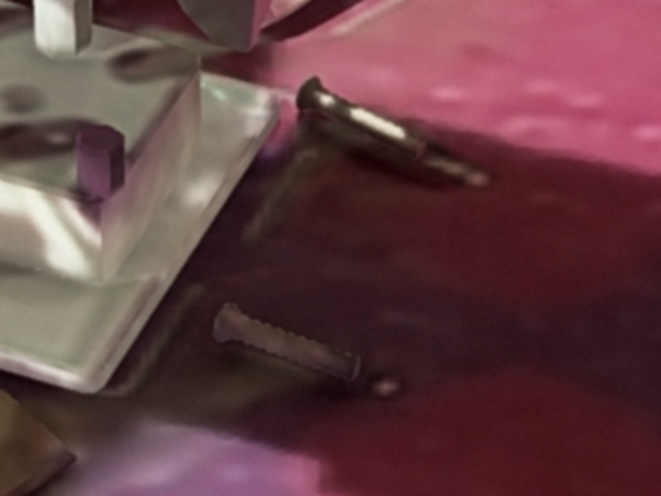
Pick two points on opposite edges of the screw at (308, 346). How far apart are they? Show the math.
Actual size ~ 1.7 cm
Edges: (216, 319), (359, 362)
Size in pixels = sqrt((359 - 216)**2 + (362 - 319)**2) = 149 px
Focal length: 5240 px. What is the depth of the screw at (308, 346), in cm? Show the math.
Depth = focal length * actual size / size in pixels = 5240 * 1.7 / 149 = 59.8 cm
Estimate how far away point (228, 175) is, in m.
0.608
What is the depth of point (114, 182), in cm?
58.5
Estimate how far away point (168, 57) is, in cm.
60.5
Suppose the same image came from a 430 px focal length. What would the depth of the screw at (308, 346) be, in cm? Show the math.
Depth = focal length * actual size / size in pixels = 430 * 1.7 / 149 = 4.9 cm
